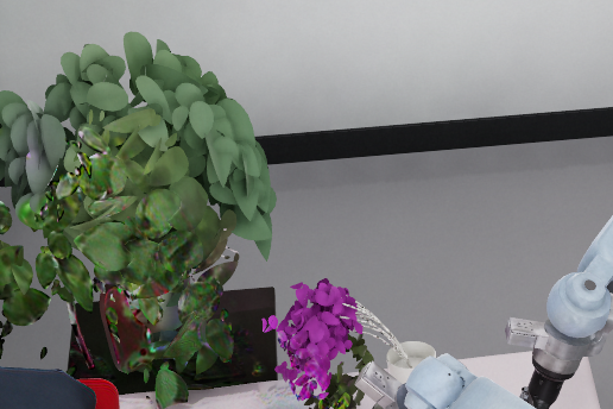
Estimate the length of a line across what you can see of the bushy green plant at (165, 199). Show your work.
Physical size ≈ 41.3 cm
Edge pixels: (57, 273), (255, 138)
Size in pixels = sqrt((255 - 57)^2 + (273 - 138)^2) = 240 px
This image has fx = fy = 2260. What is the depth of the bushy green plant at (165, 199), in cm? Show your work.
Distance from the camera = focal length * physical size / size in pixels = 2260 * 41.3 / 240 = 388.9 cm
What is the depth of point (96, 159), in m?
3.70
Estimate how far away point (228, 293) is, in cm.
417.7
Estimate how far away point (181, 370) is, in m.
3.95
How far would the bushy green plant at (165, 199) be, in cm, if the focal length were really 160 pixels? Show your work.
Distance from the camera = focal length * physical size / size in pixels = 160 * 41.3 / 240 = 27.5 cm
